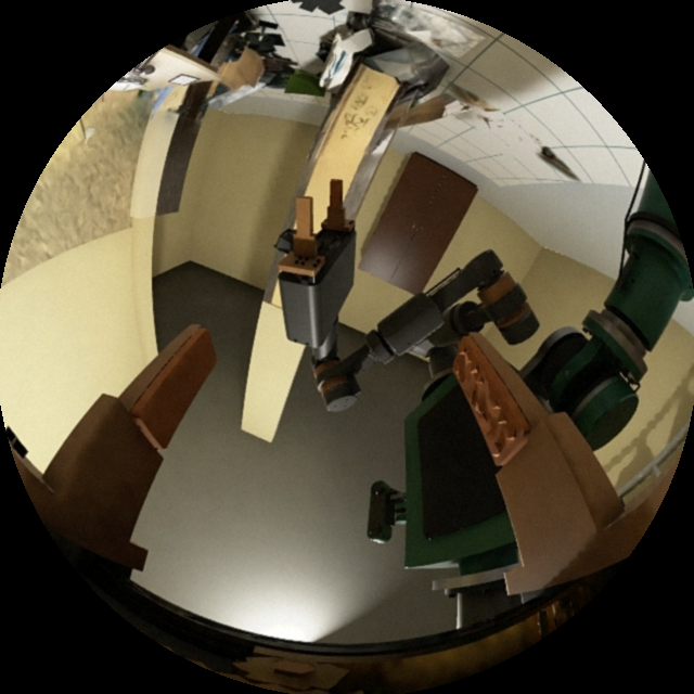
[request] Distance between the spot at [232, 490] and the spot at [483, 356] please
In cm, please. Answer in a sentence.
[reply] The spot at [232, 490] and the spot at [483, 356] sit about 199.7 centimetres from each other.
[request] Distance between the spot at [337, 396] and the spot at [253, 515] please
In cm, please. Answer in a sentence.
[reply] The spot at [337, 396] and the spot at [253, 515] sit about 169.3 centimetres from each other.
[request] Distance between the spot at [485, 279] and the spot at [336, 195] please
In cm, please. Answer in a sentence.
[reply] The spot at [485, 279] and the spot at [336, 195] sit about 23.2 centimetres from each other.
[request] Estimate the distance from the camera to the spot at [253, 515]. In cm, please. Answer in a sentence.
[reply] The estimated depth of the spot at [253, 515] from the camera is 138.5 centimetres.
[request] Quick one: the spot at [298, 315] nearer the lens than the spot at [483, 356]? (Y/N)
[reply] N.
